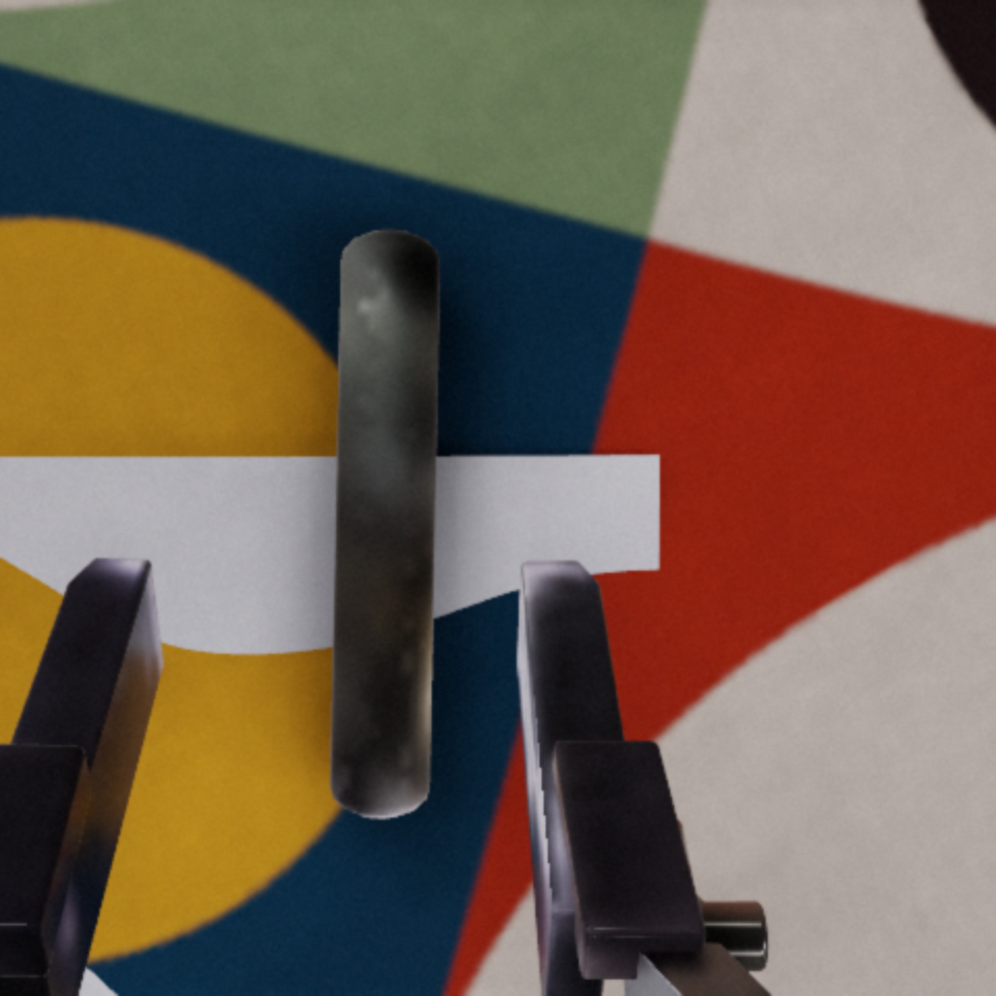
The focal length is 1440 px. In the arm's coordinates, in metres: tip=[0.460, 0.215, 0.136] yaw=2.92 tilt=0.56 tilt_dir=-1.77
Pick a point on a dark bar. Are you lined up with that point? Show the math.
Dark bar: pixel (380, 731)
Where the gripper would land: (364, 596)
Error right in the picture: about 0.002 m
Error up in the picture: about -0.020 m
Picture right, in the arm's axes = (cos(yaw), sin(yaw)) = (cos(2.92), sin(2.92)) = (-0.976, 0.220)
Picture up, in the arm's axes = (-sin(yaw), cos(yaw)) = (-0.220, -0.976)
Move = error right * picture right + error up * picture up = 0.002 * (-0.976, 0.220) + (-0.020) * (-0.220, -0.976) = (0.002, 0.020) m
Target = tip + move = (0.460, 0.215) + (0.002, 0.020) = (0.462, 0.235) m
Length of the move = sqrt(0.002^2 + 0.020^2) = 0.02010 m
Lined up (within 0.02 m)? 0.02010 >= 0.02, so no
